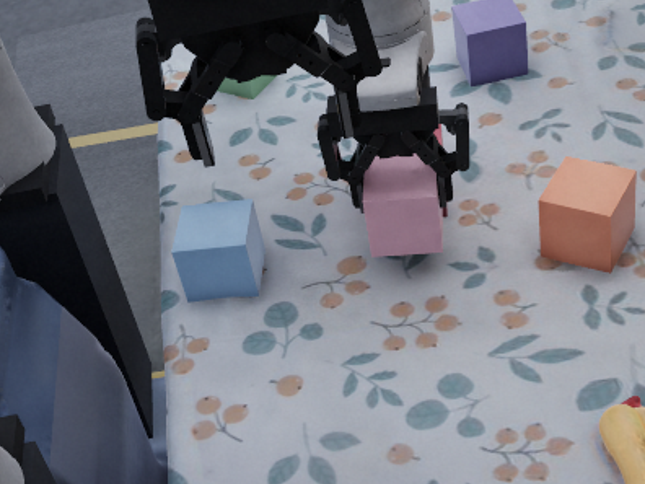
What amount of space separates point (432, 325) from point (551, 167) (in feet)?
0.828

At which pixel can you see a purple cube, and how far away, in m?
(489, 31), 1.256 m

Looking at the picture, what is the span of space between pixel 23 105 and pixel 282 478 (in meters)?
0.570

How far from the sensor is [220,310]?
1.077 meters

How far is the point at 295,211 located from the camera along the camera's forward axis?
1179 mm

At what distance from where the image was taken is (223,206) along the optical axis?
109.2cm

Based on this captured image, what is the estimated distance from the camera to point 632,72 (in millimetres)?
1272

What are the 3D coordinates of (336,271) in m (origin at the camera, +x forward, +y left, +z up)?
(1.100, -0.014, -0.029)

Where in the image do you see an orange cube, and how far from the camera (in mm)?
(601, 207), 1003 mm

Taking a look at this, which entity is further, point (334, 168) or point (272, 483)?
point (334, 168)

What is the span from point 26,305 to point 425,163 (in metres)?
0.478

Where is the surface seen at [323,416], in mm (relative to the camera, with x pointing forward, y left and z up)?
(965, -1, -149)

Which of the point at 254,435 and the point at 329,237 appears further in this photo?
the point at 329,237

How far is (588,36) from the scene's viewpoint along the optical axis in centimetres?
133.9

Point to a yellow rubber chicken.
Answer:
(632, 434)

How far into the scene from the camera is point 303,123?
4.258 ft

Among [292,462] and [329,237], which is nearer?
[292,462]

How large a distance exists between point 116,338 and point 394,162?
1.784 feet

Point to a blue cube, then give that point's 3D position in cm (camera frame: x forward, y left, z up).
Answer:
[230, 250], at (104.7, 8.6, -0.7)

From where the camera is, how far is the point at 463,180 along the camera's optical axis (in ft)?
3.856

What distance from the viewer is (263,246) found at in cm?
112.7
